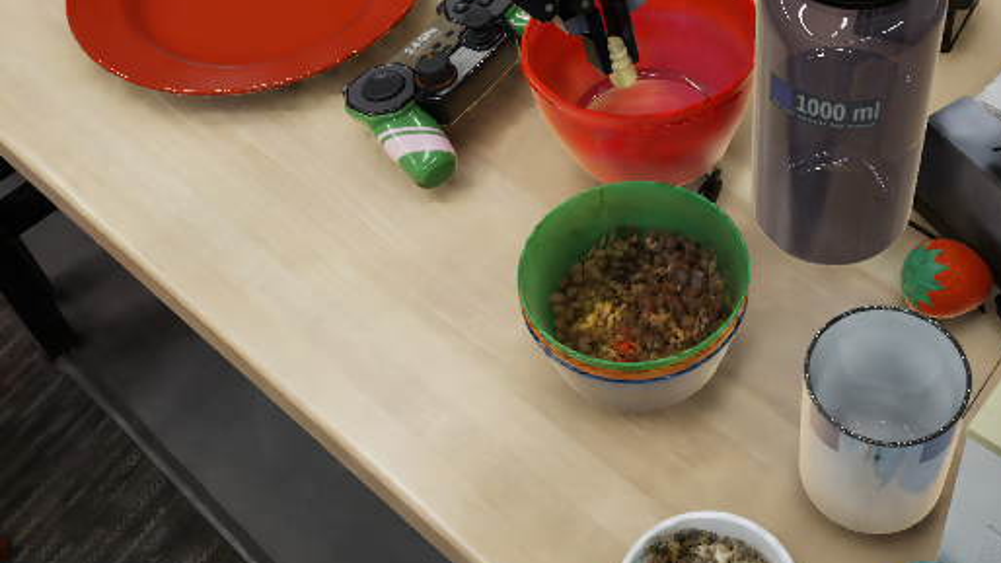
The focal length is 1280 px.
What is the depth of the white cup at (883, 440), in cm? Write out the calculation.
Real size: about 11.0 cm
Edge pixels: (878, 533), (891, 305)
Size in pixels = sqrt((891 - 878)^2 + (533 - 305)^2) = 228 px
Depth = focal length * real size / size in pixels = 1280 * 11.0 / 228 = 61.8 cm
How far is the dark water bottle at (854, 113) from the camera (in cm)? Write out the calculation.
Real size: about 8.8 cm
Edge pixels: (754, 105), (926, 119)
Size in pixels = sqrt((926 - 754)^2 + (119 - 105)^2) = 173 px
Depth = focal length * real size / size in pixels = 1280 * 8.8 / 173 = 65.1 cm
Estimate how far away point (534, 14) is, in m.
0.61
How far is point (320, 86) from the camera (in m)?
0.84
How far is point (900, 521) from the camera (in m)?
0.60
